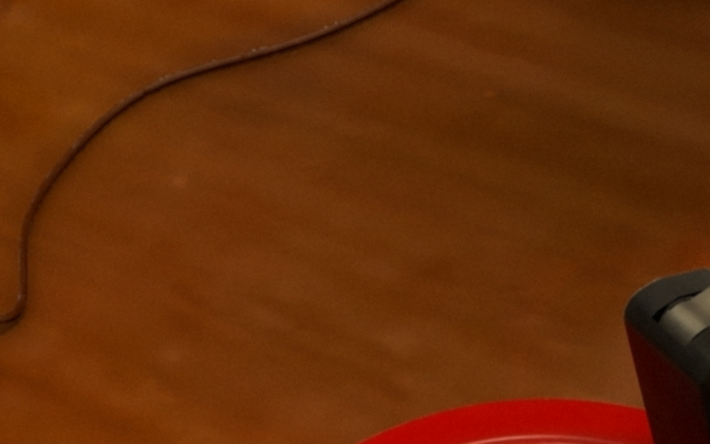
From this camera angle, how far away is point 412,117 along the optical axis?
847 mm

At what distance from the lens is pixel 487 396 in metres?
0.75

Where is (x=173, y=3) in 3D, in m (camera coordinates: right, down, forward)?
(-0.064, -0.078, 0.913)

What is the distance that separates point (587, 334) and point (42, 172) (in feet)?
0.67

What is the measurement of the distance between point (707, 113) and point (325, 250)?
0.13 metres

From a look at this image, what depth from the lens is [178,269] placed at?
0.81 metres

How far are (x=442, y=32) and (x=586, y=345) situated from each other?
0.16 metres

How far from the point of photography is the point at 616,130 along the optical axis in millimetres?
827

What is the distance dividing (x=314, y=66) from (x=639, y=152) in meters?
0.12

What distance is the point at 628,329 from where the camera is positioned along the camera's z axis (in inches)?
20.02

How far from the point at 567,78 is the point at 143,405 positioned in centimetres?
18.7

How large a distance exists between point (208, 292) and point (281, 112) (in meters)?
0.09

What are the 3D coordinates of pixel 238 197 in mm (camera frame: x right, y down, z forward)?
(-38, -8, 831)

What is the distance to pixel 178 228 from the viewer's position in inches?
32.44

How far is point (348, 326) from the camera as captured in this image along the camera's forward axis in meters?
0.78

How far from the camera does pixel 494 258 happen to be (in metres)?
0.79

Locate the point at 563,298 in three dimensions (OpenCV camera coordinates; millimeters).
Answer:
(63, 23, 774)

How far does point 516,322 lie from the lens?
0.77 m
